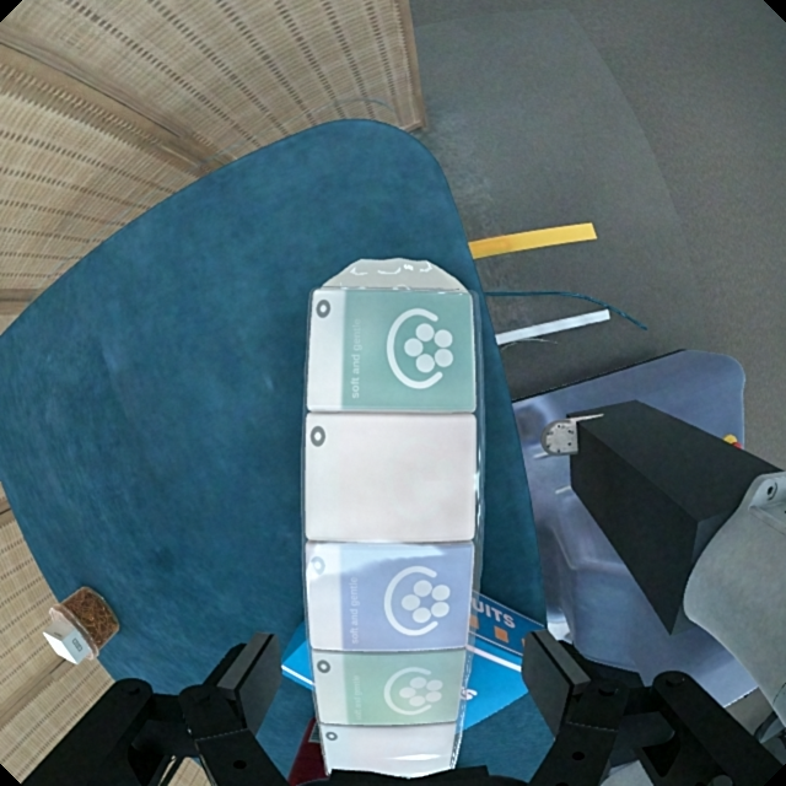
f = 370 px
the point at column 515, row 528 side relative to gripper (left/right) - right
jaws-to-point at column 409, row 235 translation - 0.7 centimetres right; 19.7 centimetres up; 7.7 centimetres forward
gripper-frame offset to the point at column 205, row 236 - 13.6 centimetres left; 21.6 centimetres up; 9.1 centimetres forward
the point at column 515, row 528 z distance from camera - 23.4 centimetres
